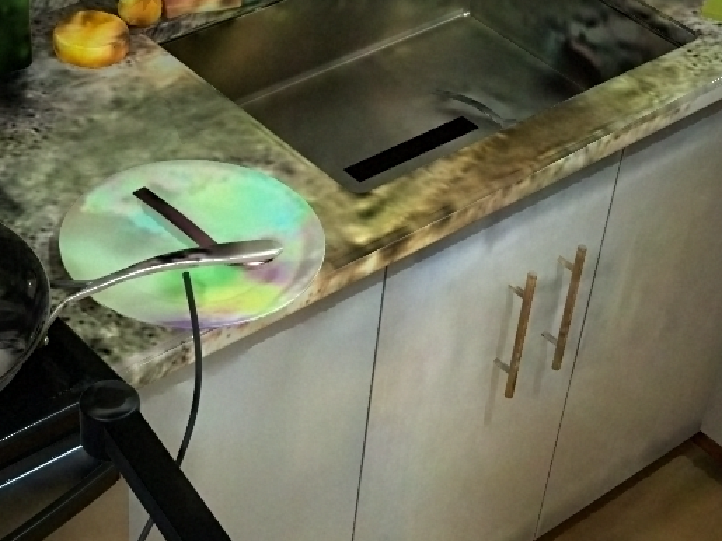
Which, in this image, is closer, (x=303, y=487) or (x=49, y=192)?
(x=49, y=192)

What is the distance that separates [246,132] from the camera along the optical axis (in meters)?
1.90

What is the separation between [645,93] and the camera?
6.680 ft

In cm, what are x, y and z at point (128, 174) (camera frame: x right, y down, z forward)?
(-25.3, -10.4, 178.8)

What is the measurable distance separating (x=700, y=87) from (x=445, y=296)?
1.392 feet

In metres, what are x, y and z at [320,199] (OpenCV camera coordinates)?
(-0.045, -0.078, 1.816)

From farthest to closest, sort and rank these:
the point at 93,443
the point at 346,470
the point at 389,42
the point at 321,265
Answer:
the point at 389,42, the point at 346,470, the point at 321,265, the point at 93,443

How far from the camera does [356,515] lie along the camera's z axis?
2113 millimetres

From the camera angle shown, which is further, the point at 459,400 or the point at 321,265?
the point at 459,400

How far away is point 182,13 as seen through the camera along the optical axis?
2.07m

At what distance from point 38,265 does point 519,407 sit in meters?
0.92

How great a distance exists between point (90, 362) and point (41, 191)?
1.128ft

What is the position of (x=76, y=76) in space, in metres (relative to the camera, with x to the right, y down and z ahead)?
(-0.340, -0.232, 1.960)

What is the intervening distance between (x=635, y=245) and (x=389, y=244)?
569mm

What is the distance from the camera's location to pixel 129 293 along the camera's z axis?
165.0 cm

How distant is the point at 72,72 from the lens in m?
1.97

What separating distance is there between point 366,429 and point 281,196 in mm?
370

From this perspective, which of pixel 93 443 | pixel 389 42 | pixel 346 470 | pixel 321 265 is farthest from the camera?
pixel 389 42

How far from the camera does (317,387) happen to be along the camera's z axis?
1884mm

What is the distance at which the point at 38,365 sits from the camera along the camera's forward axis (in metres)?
1.51

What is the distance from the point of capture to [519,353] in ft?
6.85

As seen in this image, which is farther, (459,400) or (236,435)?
(459,400)

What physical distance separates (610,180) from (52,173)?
70.9cm
